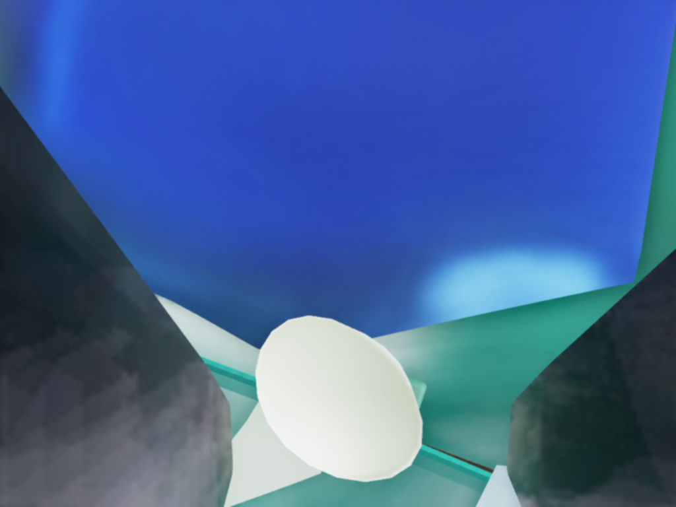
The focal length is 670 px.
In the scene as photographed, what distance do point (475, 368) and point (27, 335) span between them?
0.127 metres

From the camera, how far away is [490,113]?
0.149 m

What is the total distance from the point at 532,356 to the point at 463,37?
7.5cm

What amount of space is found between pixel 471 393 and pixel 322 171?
0.061m

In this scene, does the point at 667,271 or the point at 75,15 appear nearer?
the point at 667,271

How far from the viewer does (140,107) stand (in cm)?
14.8

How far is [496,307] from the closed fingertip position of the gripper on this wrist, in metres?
0.053

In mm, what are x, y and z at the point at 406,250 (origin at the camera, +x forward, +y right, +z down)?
(146, 15, -1)

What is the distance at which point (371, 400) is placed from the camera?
10.6cm

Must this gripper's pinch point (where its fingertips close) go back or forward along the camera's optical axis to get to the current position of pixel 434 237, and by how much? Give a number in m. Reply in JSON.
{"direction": "forward", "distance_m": 0.045}

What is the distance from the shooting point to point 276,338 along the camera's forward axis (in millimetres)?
109

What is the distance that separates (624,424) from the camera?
63 mm

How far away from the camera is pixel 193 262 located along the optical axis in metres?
0.148

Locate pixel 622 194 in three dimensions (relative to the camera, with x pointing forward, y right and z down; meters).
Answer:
(0.143, 0.061, -0.013)

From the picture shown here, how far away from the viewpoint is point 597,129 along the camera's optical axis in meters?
0.146

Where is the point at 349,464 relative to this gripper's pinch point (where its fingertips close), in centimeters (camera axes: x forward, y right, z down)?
(0.3, -0.3, 0.6)

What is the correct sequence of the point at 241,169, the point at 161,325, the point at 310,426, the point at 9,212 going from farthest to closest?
the point at 241,169 > the point at 310,426 > the point at 161,325 > the point at 9,212

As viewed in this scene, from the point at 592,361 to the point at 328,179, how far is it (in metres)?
0.088

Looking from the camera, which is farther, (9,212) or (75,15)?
(75,15)

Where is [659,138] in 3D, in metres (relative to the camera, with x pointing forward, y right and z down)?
(0.165, 0.079, -0.028)

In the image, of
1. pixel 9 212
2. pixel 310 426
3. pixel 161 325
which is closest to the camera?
pixel 9 212

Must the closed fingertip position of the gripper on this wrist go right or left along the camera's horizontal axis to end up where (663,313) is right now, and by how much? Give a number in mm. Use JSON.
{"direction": "right", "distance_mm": 22}

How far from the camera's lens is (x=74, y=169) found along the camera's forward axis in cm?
15.1

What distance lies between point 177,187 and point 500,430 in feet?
0.299

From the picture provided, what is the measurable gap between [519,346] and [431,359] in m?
0.021

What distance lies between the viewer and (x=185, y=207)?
0.486 ft

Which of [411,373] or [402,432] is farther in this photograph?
[411,373]
